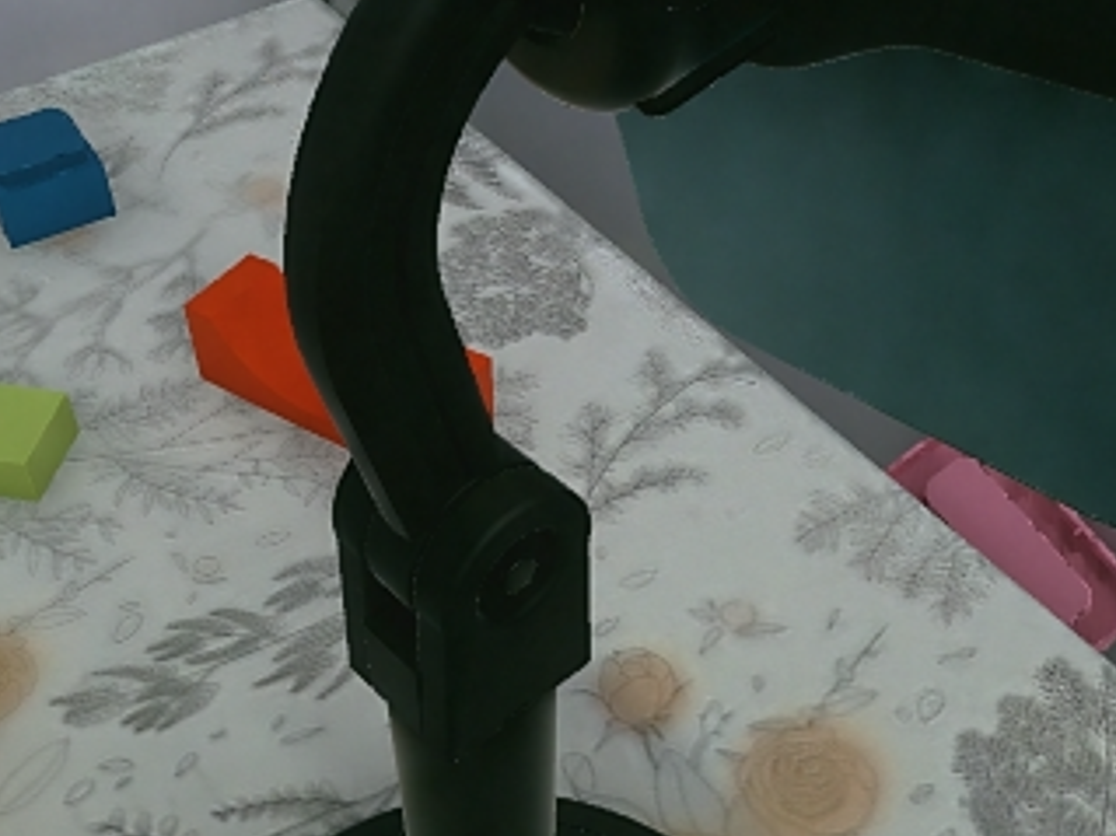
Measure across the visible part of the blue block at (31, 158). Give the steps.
Actual span ≈ 3.7 cm
Opposite edges: (17, 115), (57, 234)
Apparent span = sqrt((57 - 17)^2 + (234 - 115)^2) = 126 px
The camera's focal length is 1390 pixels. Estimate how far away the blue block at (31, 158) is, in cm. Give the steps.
Depth = focal length * actual span / apparent span = 1390 * 3.7 / 126 = 40.8 cm
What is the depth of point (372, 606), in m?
0.13
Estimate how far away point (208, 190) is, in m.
0.41
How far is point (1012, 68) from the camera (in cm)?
8.3
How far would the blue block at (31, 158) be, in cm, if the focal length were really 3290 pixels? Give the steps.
Depth = focal length * actual span / apparent span = 3290 * 3.7 / 126 = 96.6 cm
